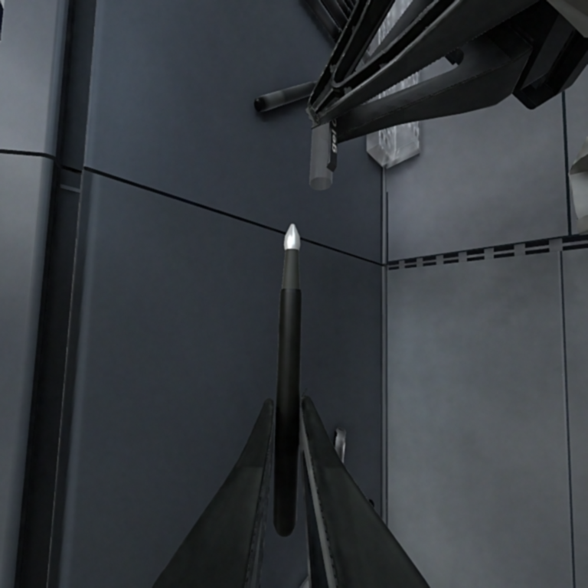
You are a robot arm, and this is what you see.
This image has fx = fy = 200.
<question>the depth at point (x=474, y=85)? A rough figure will do.</question>
<answer>8 cm</answer>
<question>How far is point (x=100, y=301) from me, looking through this camera? A rough figure will do.</question>
<answer>11 cm</answer>
<question>depth of the black pen at (x=292, y=383)
A rough figure will do.</question>
<answer>9 cm</answer>
<question>Where along the depth axis is point (x=207, y=222), counting from the camera? A rough figure will do.</question>
<answer>14 cm</answer>
